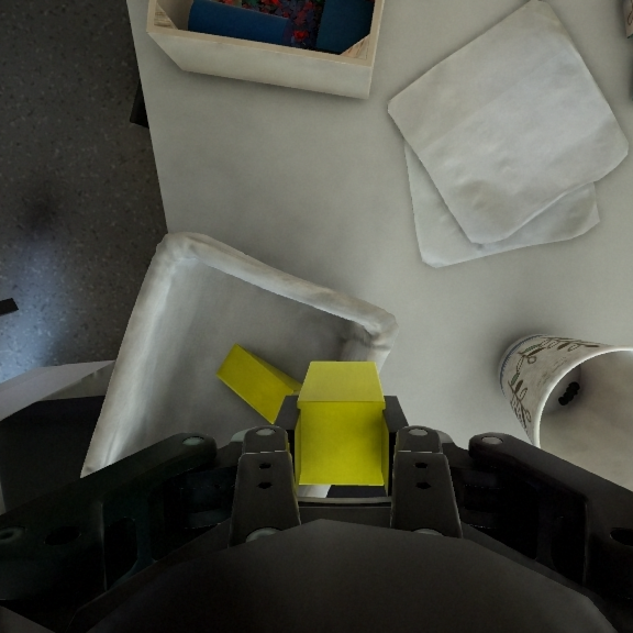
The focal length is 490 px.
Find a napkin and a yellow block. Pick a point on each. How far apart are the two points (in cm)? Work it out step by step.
Napkin: pixel (540, 146), depth: about 33.9 cm
Yellow block: pixel (337, 402), depth: about 16.2 cm
Difference in the image plane: about 20.2 cm
Depth difference = 33.9 - 16.2 = 17.7 cm
Total distance = sqrt(difference in the image plane^2 + depth difference^2) = sqrt(20.2^2 + 17.7^2) = 26.9 cm
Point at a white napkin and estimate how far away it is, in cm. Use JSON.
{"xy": [576, 213], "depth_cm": 34.8}
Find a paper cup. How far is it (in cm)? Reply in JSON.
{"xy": [606, 424], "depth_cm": 32.1}
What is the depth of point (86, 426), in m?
0.656
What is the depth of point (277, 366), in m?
0.364
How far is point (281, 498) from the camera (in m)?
0.091
